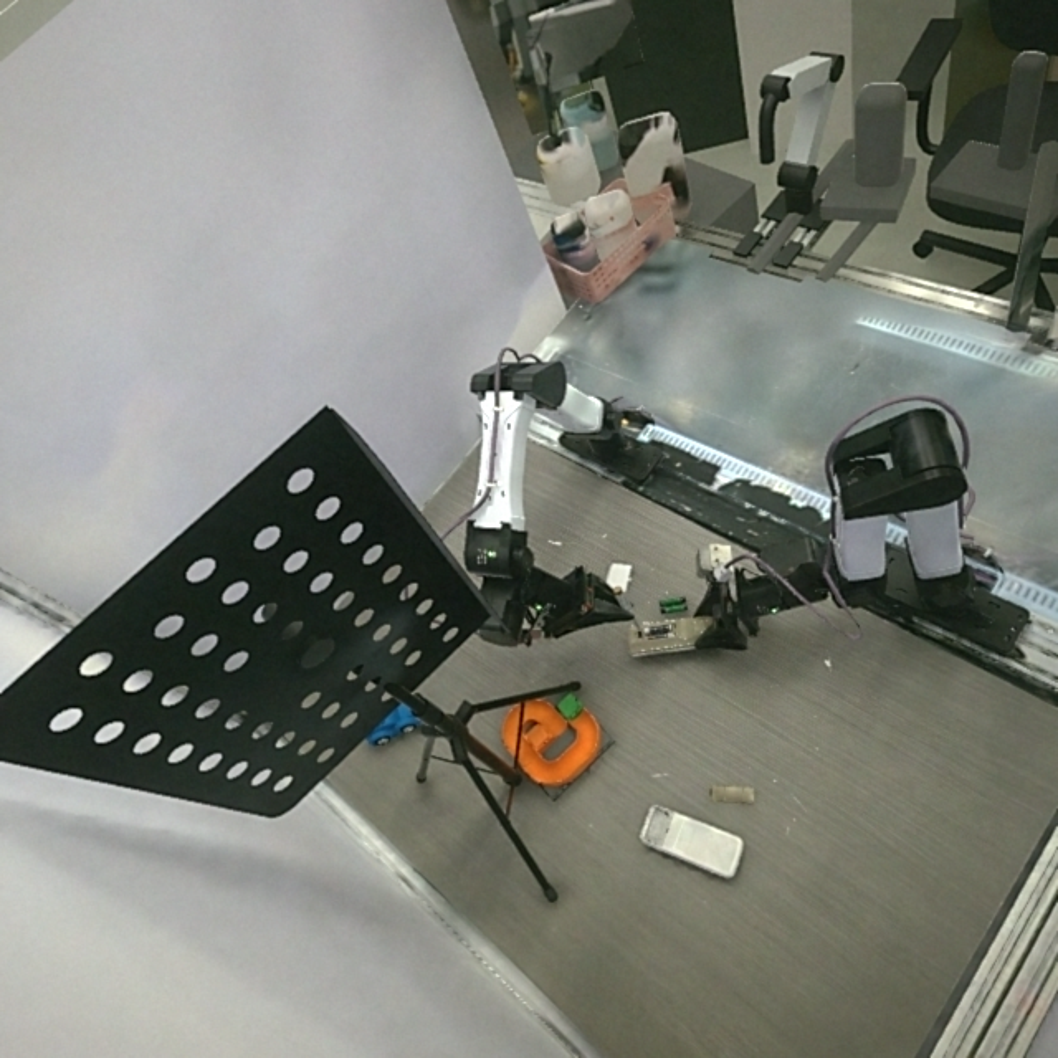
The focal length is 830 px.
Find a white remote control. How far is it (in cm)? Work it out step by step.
Pixel: (691, 837)
Opposite edges: (645, 822), (738, 860)
Size in pixels = √((738 − 645)² + (860 − 822)²) = 100 px
Real size ≈ 13.3 cm
Depth = focal length × real size / size in pixels = 830 × 13.3 / 100 = 110.4 cm
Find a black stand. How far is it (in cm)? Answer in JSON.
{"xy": [288, 663], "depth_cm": 76.2}
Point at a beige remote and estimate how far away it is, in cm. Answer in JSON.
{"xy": [686, 638], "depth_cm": 125.1}
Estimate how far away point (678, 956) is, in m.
1.080
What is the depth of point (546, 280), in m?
1.685
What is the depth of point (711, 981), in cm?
105.5
